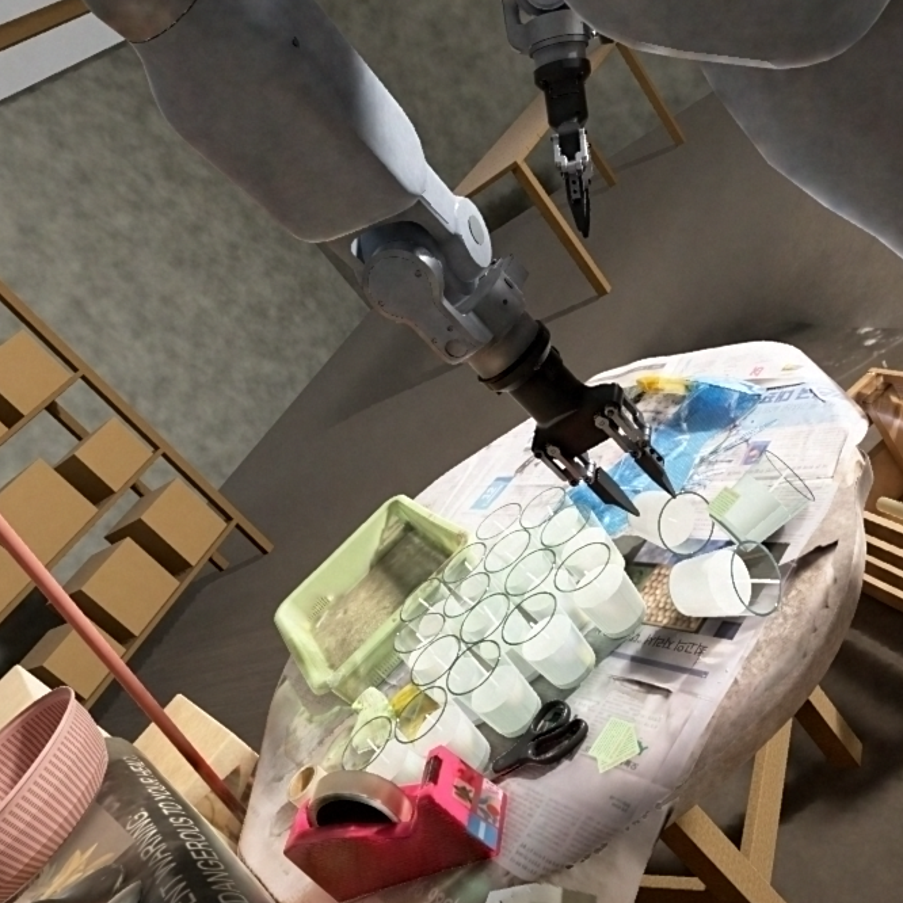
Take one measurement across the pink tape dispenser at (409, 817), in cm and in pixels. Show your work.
True span ≈ 22.4 cm
Opposite edges: (283, 855), (502, 790)
Span in the image = √((502 - 283)² + (855 - 790)²) = 228 px
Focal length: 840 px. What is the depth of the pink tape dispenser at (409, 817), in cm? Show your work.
Depth = focal length · true span / span in the image = 840 · 22.4 / 228 = 82.5 cm
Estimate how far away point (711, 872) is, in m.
1.011
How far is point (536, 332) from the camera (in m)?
0.655
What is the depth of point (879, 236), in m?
0.546
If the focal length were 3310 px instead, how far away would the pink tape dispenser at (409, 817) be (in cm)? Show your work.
Depth = focal length · true span / span in the image = 3310 · 22.4 / 228 = 325.2 cm
